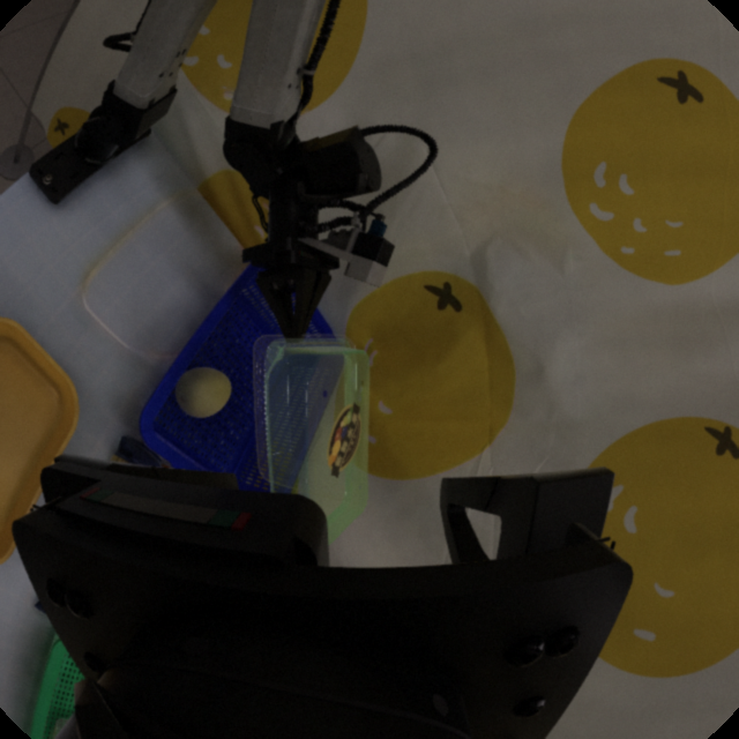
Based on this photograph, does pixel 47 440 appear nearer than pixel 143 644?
No

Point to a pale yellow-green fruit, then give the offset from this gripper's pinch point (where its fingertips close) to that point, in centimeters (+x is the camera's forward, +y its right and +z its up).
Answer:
[208,394], offset (28.8, -19.9, 1.8)

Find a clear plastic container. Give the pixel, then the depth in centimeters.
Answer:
[295,412], 21.9 centimeters

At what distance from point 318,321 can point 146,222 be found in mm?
333

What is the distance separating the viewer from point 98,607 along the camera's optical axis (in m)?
0.033

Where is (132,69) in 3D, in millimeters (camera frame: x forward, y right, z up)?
(188, -234, 295)

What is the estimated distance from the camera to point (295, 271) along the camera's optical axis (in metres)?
0.332

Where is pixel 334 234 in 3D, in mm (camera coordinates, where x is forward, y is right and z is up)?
(335, -36, 138)

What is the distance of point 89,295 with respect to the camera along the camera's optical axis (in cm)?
33.6

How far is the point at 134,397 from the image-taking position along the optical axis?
39.3 cm

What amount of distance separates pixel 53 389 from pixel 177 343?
0.662 ft

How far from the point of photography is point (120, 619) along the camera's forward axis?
0.033 m

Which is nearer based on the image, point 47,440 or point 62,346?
point 47,440

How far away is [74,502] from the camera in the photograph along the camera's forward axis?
4.1cm

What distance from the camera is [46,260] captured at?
10.93 inches

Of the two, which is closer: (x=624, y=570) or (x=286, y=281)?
(x=624, y=570)

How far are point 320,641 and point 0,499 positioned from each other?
0.462 meters

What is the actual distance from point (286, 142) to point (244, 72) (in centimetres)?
10.2

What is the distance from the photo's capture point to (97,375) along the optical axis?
34.7 cm
